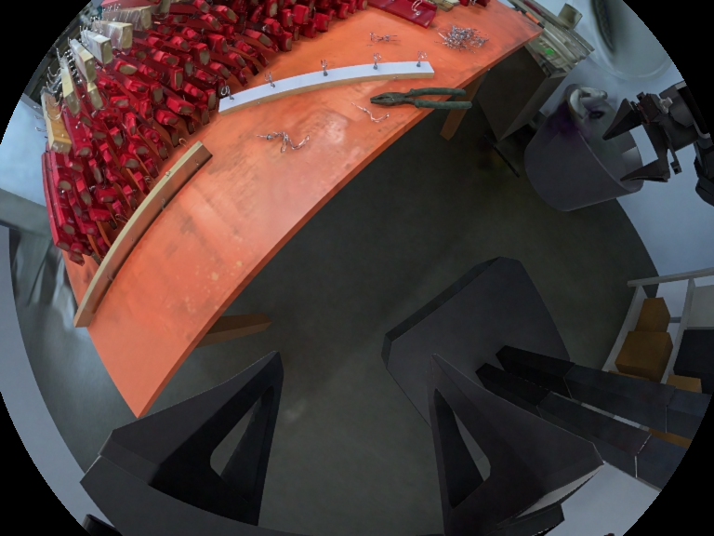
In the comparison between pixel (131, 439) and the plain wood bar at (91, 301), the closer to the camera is pixel (131, 439).
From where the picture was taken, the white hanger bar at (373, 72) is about 350 mm away.
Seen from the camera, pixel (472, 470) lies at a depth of 67 mm.
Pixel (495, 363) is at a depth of 767 mm.
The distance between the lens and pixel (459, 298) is 799 mm.
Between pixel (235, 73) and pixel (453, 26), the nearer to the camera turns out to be pixel (235, 73).
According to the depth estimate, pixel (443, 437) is 78 mm from the camera.
